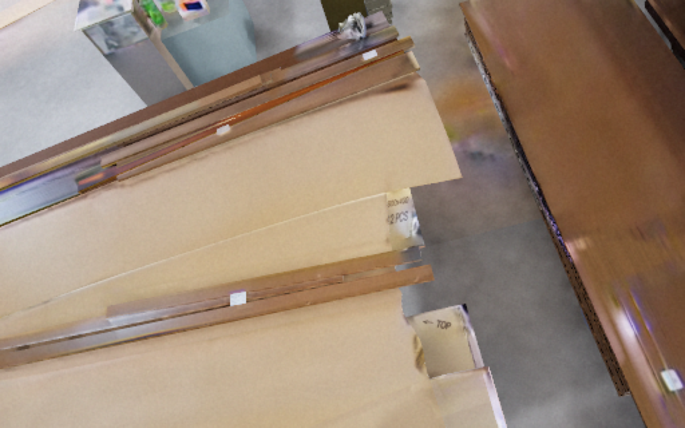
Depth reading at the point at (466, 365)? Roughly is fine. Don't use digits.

One hundred forty-eight centimetres.

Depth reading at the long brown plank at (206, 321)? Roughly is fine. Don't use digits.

One hundred seventy-eight centimetres.

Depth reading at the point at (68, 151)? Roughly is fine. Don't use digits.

Two hundred thirty-four centimetres.

